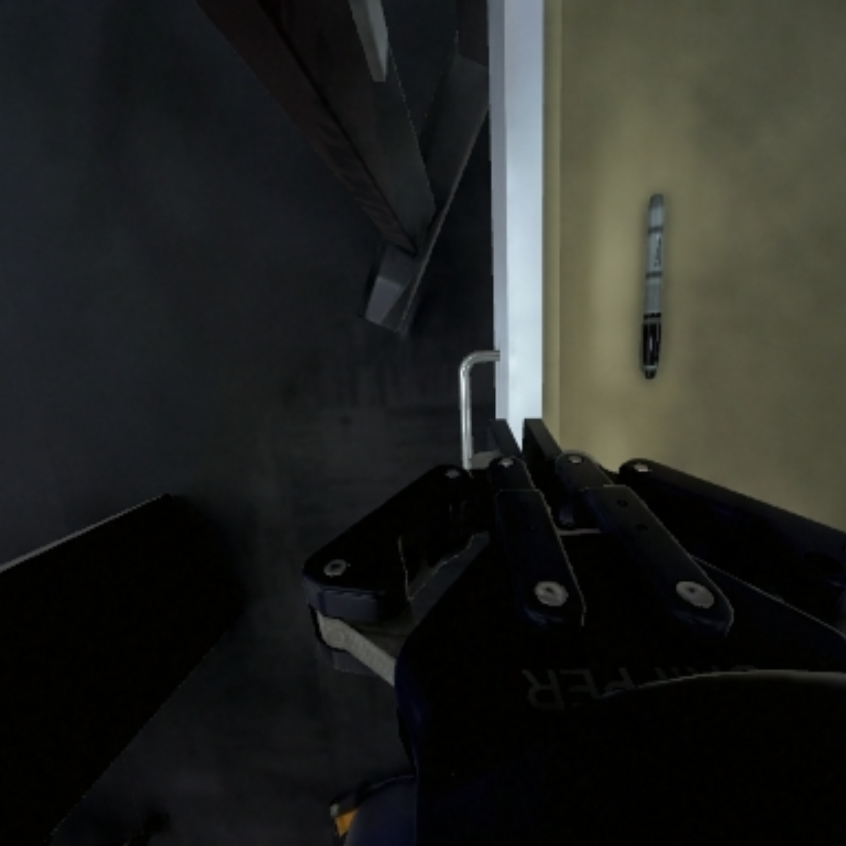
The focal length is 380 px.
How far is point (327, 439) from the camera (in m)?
0.960
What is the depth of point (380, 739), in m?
1.119
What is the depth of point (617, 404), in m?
0.321
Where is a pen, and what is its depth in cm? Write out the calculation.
Location: (655, 305)
Endpoints: (652, 312), (657, 194)
Span in pixels = sqrt((657 - 652)**2 + (312 - 194)**2) = 118 px
Physical span ~ 8.4 cm
Distance from the camera = focal length * physical span / span in pixels = 380 * 8.4 / 118 = 27.1 cm
